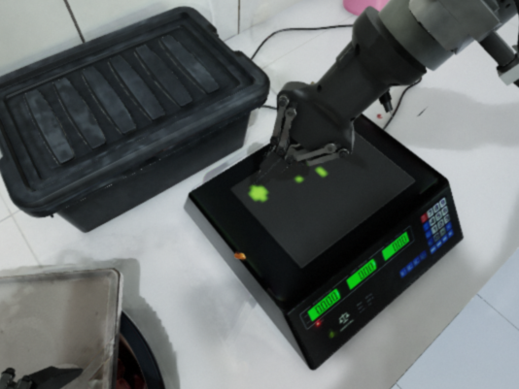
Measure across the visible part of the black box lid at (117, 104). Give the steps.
Physical span ≈ 40.0 cm
Edges: (0, 152), (244, 53)
Span in the image = √((244 − 0)² + (152 − 53)²) = 263 px
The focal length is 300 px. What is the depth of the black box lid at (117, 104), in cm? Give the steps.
Depth = focal length × physical span ÷ span in the image = 300 × 40.0 ÷ 263 = 45.6 cm
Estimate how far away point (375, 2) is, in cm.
73.7
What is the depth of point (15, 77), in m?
0.485
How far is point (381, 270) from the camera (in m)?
0.428
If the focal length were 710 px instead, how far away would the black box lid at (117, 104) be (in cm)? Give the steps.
Depth = focal length × physical span ÷ span in the image = 710 × 40.0 ÷ 263 = 108.0 cm
